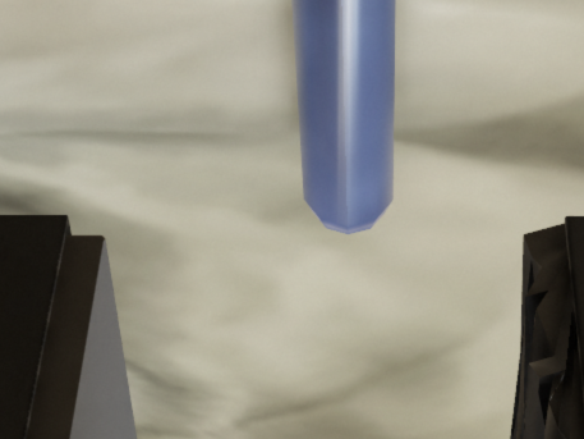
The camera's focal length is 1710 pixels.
Comparing the spot at (506, 12) with the spot at (244, 399), the object at greater depth is the spot at (244, 399).
The range from the camera to the spot at (51, 237) is 0.135 metres.
The Euclidean distance from the spot at (422, 55) to the spot at (506, 12) measures 0.010 metres.
From the viewpoint of this photo, the spot at (216, 88) is 0.176 metres away.
The distance from the camera to the spot at (422, 55) is 0.176 metres.
